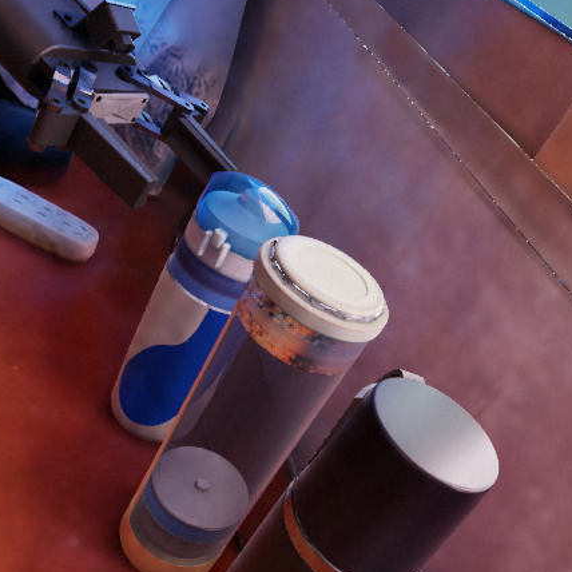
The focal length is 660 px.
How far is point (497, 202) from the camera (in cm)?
40.9
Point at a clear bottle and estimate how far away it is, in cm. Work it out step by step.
Position in the image: (182, 537)
Opposite edges: (179, 410), (277, 471)
Apparent size = √((277 - 179)² + (471 - 410)²) = 115 px
True size ≈ 6.5 cm
Depth = focal length × true size / apparent size = 660 × 6.5 / 115 = 37.3 cm
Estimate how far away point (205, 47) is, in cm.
74.4
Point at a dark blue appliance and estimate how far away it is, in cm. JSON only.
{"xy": [3, 132], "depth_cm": 63.7}
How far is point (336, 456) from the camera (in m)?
0.24
